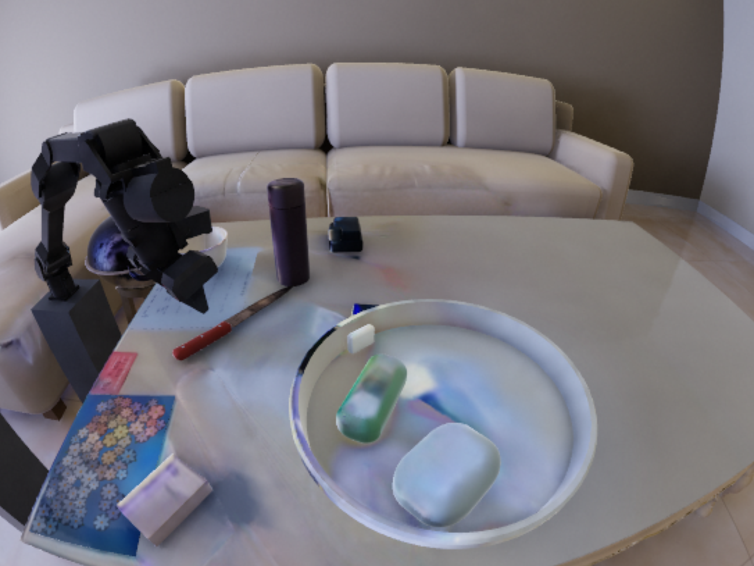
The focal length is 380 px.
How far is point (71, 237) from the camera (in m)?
1.114
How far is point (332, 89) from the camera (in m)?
1.824
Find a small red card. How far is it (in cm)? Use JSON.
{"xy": [118, 370], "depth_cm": 49.7}
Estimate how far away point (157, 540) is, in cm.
27.8
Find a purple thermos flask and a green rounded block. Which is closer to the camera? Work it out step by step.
Purple thermos flask: pixel (292, 228), depth ≈ 62.7 cm
Green rounded block: pixel (375, 394), depth ≈ 32.9 cm
Compare the depths: 32.9 < 62.7
Closer: green rounded block
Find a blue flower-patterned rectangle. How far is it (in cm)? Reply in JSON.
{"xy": [109, 431], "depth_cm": 40.0}
